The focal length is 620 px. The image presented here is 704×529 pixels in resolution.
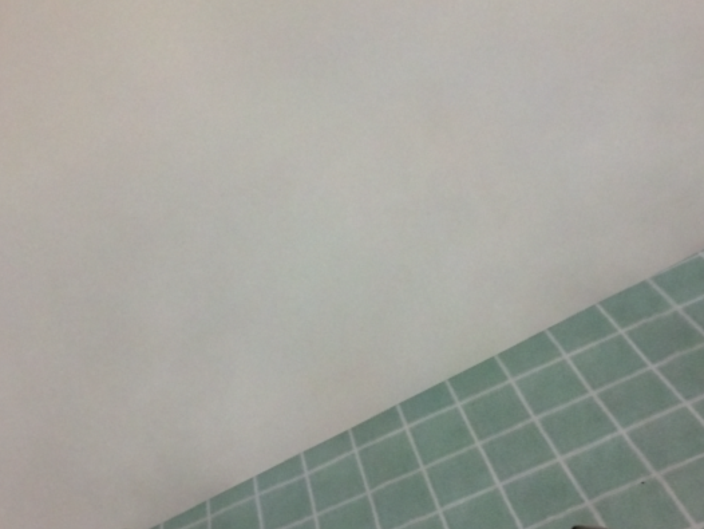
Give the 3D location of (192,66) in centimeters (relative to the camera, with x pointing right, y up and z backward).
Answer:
(-9.2, 11.3, -35.5)

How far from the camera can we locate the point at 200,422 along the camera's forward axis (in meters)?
0.496

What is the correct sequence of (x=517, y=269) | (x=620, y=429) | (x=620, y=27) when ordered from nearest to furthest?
(x=620, y=27) → (x=620, y=429) → (x=517, y=269)

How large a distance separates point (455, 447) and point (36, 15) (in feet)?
1.338

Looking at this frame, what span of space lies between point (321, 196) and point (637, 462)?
28.0cm

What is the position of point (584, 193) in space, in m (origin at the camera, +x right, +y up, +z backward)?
(0.173, 0.053, -0.479)

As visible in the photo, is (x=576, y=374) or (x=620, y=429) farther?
(x=576, y=374)

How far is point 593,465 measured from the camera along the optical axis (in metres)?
0.442

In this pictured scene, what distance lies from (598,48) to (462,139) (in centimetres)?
10.3

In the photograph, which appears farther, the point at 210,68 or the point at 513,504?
the point at 513,504

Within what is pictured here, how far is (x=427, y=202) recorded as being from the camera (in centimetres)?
44.6

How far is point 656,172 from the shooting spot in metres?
0.487

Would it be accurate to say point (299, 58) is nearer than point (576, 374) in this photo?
Yes

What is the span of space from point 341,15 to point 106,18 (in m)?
0.130

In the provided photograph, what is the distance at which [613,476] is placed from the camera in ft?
1.410

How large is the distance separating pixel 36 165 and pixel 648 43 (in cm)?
39.6

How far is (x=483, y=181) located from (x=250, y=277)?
0.178m

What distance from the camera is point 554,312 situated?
1.761 ft

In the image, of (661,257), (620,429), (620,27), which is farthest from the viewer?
(661,257)

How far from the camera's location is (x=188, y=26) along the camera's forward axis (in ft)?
1.126

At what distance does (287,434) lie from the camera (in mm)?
529

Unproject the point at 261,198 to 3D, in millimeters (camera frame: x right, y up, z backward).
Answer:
(-60, 43, -409)

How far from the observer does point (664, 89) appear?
1.476 feet
